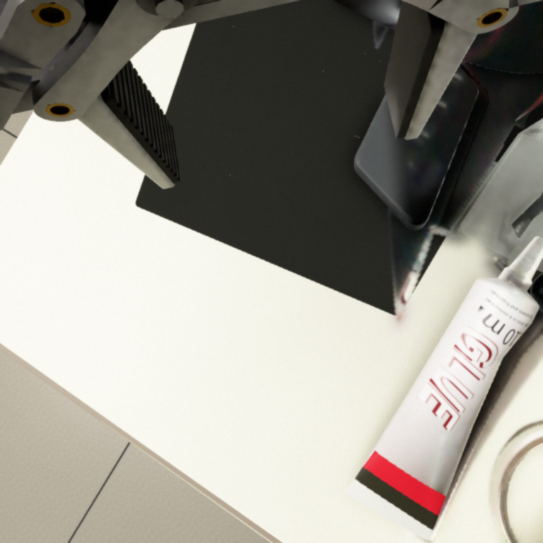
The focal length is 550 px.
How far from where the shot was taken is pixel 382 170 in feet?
1.065

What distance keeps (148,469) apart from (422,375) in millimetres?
918

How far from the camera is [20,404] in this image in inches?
45.31

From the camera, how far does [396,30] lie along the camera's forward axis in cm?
15.5

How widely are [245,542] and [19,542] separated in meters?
0.471

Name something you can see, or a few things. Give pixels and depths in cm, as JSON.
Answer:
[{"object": "thin ring", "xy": [527, 445], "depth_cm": 30.9}, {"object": "glue tube", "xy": [416, 442], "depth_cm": 30.6}]

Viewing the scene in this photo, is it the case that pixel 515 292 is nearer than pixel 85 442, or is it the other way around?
pixel 515 292

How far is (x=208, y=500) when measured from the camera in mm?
1073

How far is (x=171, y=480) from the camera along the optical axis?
3.569ft

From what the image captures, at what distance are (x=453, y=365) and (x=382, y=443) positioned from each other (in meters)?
0.063

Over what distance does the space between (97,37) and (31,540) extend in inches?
49.82

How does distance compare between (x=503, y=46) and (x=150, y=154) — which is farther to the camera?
(x=503, y=46)

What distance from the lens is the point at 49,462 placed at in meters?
1.129

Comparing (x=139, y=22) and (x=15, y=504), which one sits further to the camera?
(x=15, y=504)

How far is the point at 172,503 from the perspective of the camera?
1083 mm

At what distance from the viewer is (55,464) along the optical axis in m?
1.127

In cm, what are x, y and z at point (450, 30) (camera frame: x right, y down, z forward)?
(4.0, -5.4, 12.4)

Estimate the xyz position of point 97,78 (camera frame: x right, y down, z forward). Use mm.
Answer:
(-35, -38, 110)
